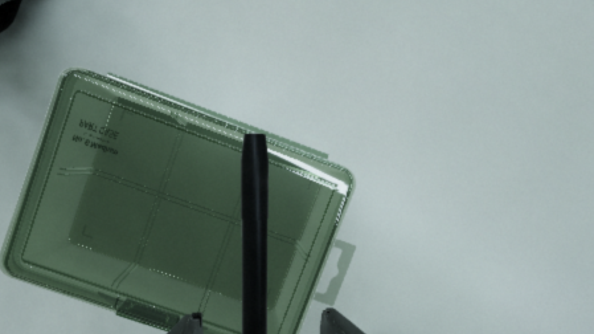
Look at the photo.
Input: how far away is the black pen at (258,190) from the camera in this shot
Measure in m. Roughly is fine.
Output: 0.13 m or so.
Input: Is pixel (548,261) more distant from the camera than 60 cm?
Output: no
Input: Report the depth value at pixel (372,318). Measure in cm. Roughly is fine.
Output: Pixel (372,318) sits about 22 cm away.
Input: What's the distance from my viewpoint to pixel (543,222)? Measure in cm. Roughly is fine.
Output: Maybe 24 cm.
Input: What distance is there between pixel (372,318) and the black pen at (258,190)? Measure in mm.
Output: Just about 154 mm.
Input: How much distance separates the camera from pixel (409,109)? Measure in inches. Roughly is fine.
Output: Close to 9 in.
